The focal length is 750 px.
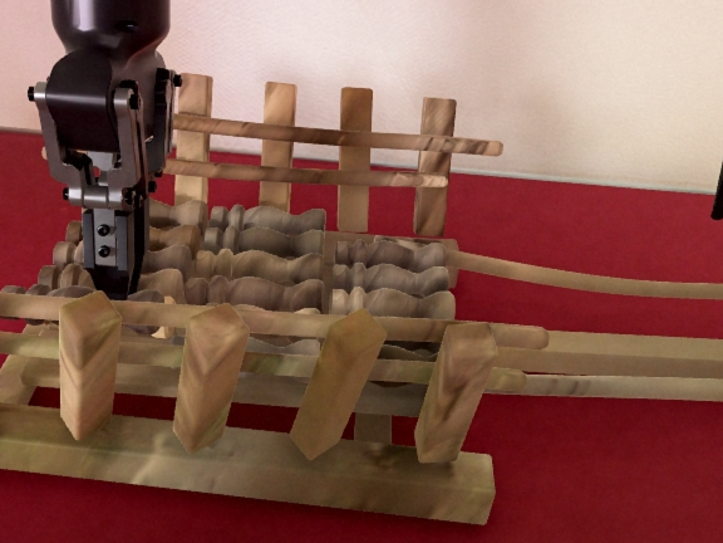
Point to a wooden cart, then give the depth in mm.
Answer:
[84, 371], 305 mm

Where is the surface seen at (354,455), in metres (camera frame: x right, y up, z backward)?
(-0.003, -0.090, -0.366)

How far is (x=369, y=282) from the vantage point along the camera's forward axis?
42.9cm

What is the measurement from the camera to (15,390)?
0.41 m

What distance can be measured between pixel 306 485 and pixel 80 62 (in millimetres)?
215

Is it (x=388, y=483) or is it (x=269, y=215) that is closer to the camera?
(x=388, y=483)

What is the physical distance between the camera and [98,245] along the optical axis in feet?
1.09

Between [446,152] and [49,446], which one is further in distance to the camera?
[446,152]

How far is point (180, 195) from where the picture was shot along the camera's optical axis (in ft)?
1.61

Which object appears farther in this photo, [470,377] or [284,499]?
[284,499]

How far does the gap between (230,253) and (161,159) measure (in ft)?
0.29

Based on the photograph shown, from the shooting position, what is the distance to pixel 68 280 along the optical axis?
401 millimetres

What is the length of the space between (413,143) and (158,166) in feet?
0.58

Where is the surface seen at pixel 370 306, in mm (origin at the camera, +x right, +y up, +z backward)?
(5, -19, -410)

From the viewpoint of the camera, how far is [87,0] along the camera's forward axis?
293mm

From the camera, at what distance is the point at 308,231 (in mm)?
453

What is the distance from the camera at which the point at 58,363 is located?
0.38 meters

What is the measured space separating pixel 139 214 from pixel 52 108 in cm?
8.0
